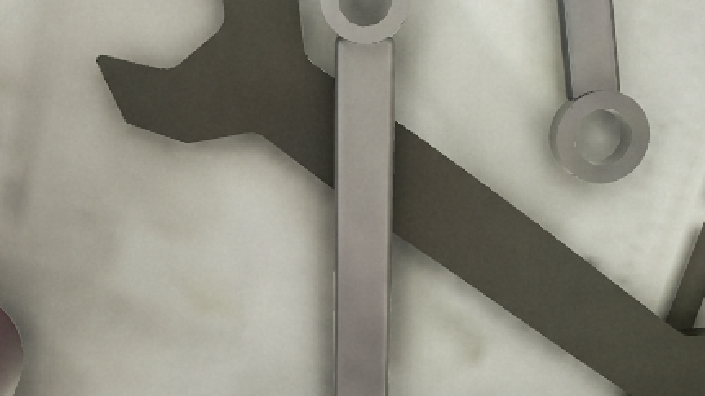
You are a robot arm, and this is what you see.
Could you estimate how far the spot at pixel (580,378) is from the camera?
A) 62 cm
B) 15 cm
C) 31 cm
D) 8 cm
B

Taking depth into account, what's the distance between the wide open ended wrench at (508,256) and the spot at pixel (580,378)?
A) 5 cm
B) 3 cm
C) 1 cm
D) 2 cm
B

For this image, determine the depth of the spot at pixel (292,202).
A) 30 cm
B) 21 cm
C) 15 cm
C

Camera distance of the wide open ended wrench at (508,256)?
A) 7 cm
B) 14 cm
B

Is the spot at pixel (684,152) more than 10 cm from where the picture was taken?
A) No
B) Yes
B

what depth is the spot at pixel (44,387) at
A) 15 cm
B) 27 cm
A

